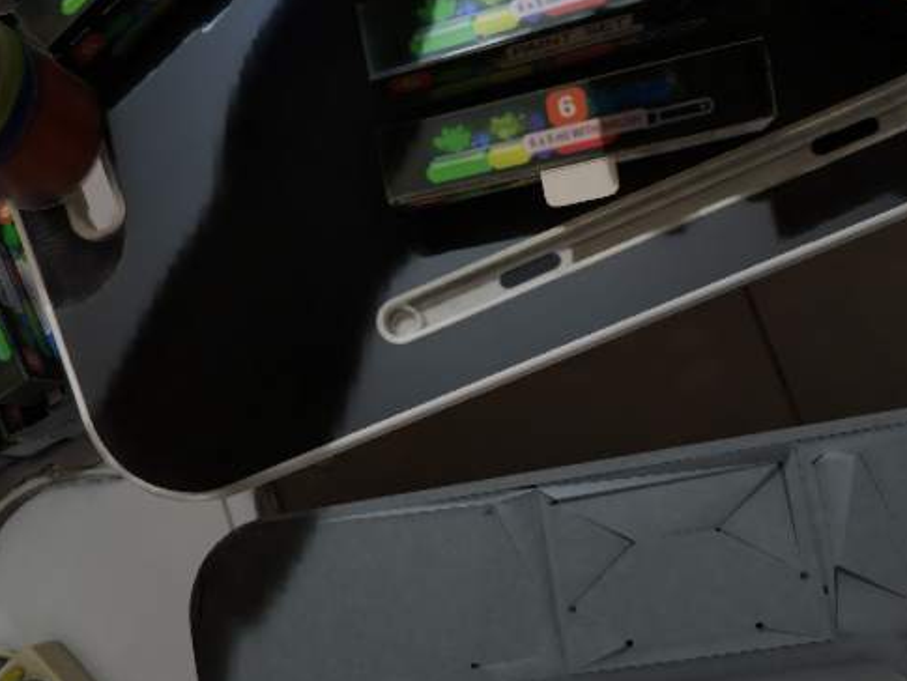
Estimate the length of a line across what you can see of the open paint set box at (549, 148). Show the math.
Actual span ≈ 17.1 cm
Endpoints: (385, 188), (773, 94)
Span in pixels = √((773 - 385)² + (188 - 94)²) = 399 px
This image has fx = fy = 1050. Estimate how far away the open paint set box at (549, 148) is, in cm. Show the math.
Distance = focal length · actual span / span in pixels = 1050 · 17.1 / 399 = 45.0 cm
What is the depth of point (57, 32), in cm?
51.2
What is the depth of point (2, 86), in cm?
46.4
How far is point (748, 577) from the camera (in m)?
0.486
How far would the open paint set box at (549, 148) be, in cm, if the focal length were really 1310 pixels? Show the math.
Distance = focal length · actual span / span in pixels = 1310 · 17.1 / 399 = 56.1 cm
